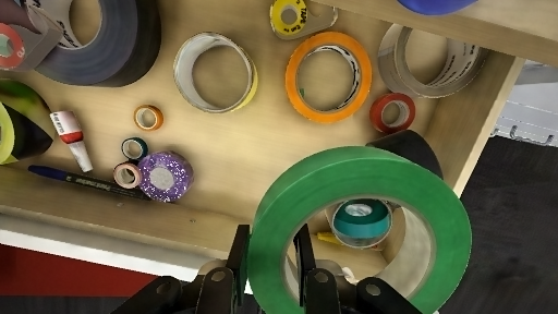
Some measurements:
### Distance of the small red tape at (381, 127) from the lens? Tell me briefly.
Roughly 29.0 cm from the viewpoint.

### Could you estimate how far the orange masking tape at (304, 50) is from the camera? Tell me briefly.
Depth: 26.3 cm.

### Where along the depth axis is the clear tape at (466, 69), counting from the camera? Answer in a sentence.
That's 24.8 cm.

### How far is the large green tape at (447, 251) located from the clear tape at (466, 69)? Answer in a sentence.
The distance is about 23.5 cm.

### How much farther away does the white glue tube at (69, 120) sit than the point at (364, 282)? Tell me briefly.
Just about 20.7 cm.

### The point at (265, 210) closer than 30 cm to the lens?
Yes

